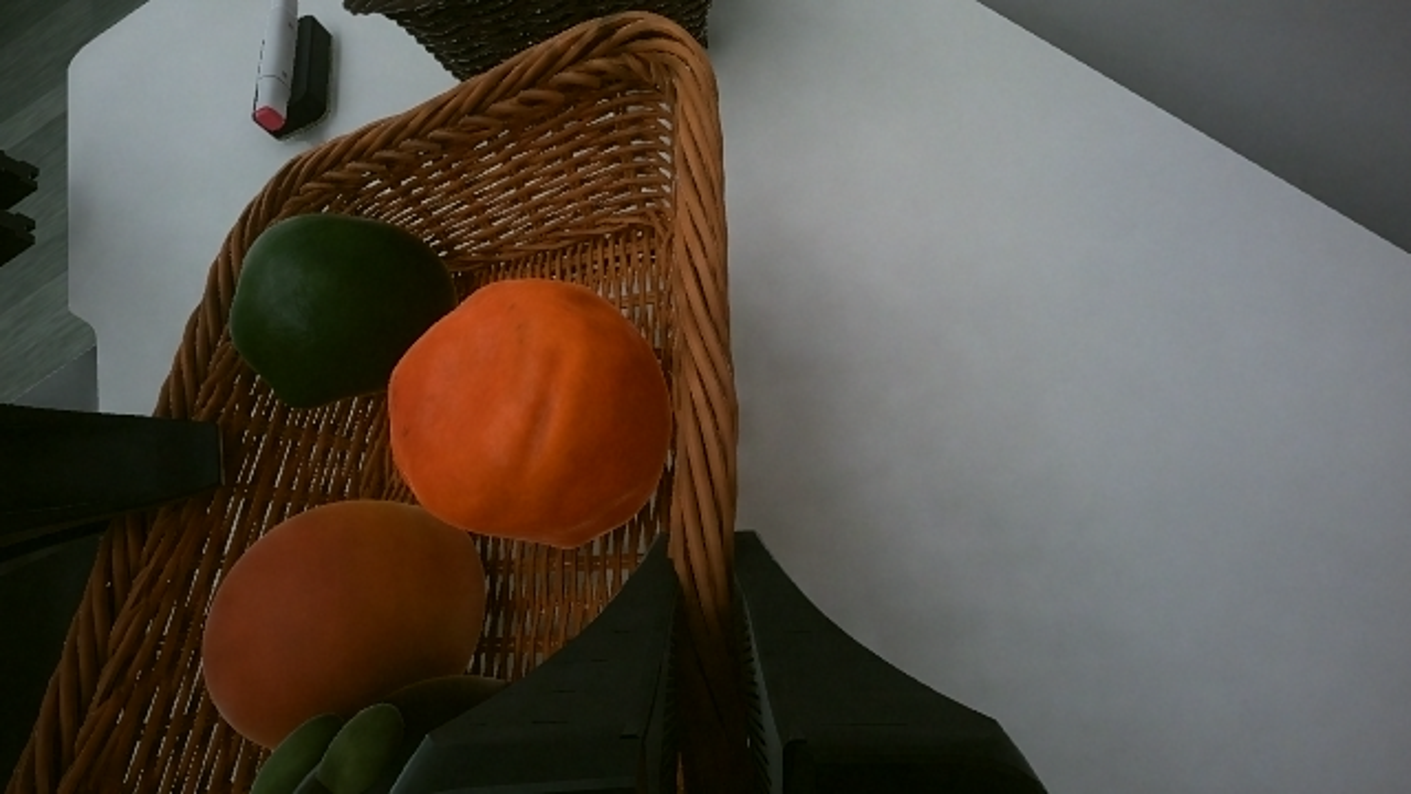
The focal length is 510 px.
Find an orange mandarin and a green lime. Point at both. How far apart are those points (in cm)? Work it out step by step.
Orange mandarin: at (565, 378), depth ≈ 11.2 cm
Green lime: at (314, 294), depth ≈ 16.0 cm
Gap across the image ≈ 9.6 cm
Depth gap = 16.0 - 11.2 = 4.8 cm
Distance = sqrt(gap across the image^2 + depth gap^2) = sqrt(9.6^2 + 4.8^2) = 10.7 cm
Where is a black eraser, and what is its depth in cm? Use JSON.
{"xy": [316, 78], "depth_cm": 38.4}
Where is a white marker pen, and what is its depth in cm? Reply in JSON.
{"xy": [281, 56], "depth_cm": 37.5}
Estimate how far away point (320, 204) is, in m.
0.21
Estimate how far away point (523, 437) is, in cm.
11.0
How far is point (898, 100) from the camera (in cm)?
26.6
